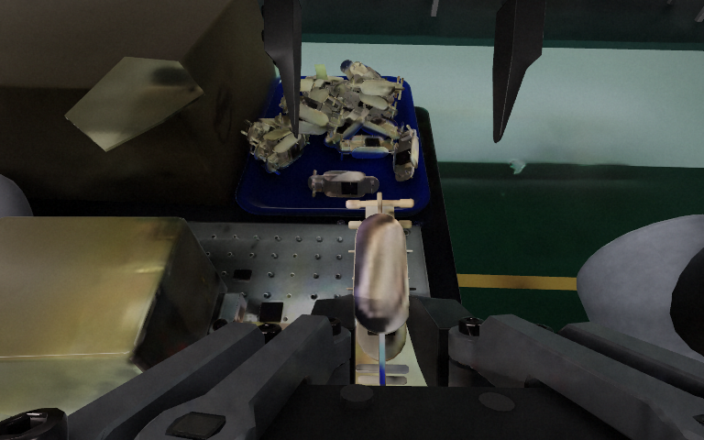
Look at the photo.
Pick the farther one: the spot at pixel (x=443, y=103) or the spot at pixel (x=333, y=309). the spot at pixel (x=443, y=103)
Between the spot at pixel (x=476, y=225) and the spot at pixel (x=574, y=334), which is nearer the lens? the spot at pixel (x=574, y=334)
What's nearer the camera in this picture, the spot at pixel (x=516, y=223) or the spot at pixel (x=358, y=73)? the spot at pixel (x=358, y=73)
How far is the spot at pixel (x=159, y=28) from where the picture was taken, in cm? 39.7 cm
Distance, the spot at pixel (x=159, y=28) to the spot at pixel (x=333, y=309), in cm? 44.2 cm
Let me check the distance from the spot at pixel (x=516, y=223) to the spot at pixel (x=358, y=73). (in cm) 105.7 cm
